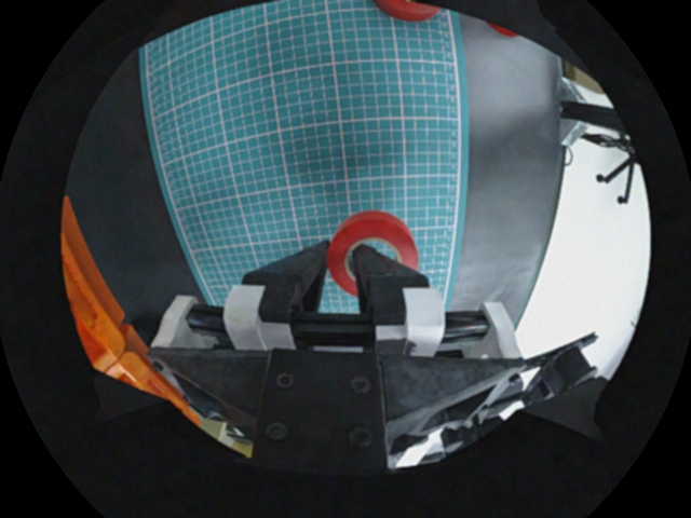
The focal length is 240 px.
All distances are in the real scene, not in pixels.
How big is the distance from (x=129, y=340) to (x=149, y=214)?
158 millimetres

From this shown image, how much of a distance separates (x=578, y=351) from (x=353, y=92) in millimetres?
539

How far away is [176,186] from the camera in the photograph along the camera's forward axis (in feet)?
0.641

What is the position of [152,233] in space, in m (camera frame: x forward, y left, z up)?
(0.225, 0.229, 0.030)

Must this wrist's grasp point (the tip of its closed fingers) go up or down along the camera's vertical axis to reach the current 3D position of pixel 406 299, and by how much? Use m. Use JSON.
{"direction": "down", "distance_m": 0.021}

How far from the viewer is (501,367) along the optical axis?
0.216ft

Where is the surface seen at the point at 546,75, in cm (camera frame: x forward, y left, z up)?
(12.9, -19.6, 18.0)

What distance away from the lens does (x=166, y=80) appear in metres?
0.139

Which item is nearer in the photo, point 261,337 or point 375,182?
point 261,337

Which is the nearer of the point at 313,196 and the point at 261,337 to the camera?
the point at 261,337

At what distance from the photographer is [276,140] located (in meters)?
0.179

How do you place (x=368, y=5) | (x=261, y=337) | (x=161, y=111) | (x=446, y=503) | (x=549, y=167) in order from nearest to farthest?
(x=446, y=503), (x=261, y=337), (x=368, y=5), (x=161, y=111), (x=549, y=167)

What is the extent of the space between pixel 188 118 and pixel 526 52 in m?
0.320

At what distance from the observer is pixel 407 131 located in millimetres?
174

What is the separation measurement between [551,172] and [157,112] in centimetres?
40.3

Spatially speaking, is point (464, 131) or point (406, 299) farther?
point (464, 131)

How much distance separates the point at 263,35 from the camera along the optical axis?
129mm

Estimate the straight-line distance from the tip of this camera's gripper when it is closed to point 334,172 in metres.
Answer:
0.071

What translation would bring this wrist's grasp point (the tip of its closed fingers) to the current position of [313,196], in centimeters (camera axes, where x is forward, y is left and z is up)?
(3.7, 2.4, 4.8)

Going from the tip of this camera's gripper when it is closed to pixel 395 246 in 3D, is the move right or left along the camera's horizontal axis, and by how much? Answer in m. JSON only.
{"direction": "right", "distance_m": 0.034}

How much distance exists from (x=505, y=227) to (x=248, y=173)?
258mm

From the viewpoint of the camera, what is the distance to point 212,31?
0.121 meters

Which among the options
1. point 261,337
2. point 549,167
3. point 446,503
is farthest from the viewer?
point 549,167

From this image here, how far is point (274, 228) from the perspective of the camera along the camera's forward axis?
0.723 ft

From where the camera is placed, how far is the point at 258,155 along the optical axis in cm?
18.5

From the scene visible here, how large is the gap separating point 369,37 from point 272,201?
0.164m

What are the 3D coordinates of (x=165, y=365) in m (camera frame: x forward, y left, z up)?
(0.066, 0.066, -0.039)
